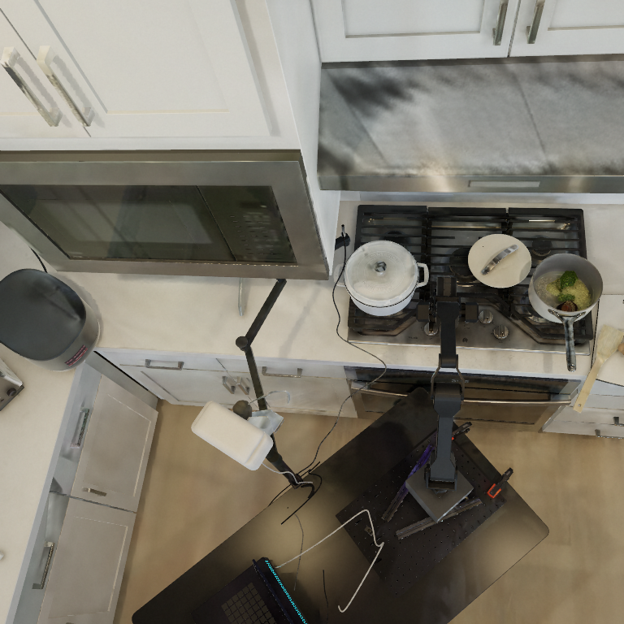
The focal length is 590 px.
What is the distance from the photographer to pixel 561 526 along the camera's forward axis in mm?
2513

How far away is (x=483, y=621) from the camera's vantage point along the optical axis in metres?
2.412

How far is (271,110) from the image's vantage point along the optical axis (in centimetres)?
100.6

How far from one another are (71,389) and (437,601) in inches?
54.23

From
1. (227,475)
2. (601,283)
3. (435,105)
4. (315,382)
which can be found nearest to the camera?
(435,105)

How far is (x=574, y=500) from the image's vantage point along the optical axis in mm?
2547

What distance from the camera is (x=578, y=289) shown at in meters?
1.870

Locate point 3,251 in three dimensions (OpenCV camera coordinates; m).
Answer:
(-1.214, -0.238, 2.340)

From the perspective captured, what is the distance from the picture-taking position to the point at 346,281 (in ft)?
6.182

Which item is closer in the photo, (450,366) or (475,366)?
(450,366)

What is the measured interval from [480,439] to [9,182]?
2.196 meters

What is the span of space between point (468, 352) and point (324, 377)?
55.2 centimetres

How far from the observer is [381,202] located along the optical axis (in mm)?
2186

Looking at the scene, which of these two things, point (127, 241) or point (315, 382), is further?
point (315, 382)

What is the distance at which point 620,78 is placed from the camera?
114.5 centimetres

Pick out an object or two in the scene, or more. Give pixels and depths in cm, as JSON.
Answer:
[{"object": "white rounded box", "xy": [234, 431], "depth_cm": 130.2}, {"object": "rice cooker", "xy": [62, 333], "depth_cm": 195.7}, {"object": "white cutting board", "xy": [609, 314], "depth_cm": 188.4}, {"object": "wooden spatula", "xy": [605, 349], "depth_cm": 183.4}]

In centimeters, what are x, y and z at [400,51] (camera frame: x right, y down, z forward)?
(17.6, -52.1, 118.9)

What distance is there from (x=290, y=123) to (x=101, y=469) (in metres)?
1.821
